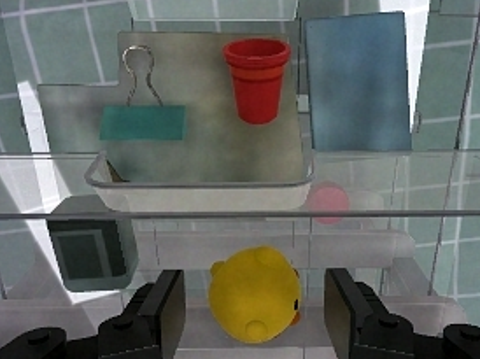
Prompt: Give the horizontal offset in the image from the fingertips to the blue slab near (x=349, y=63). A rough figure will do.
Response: 4 centimeters right.

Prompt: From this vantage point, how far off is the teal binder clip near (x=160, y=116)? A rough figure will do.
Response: 20 centimeters.

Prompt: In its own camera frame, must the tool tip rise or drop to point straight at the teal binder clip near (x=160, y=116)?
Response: Up.

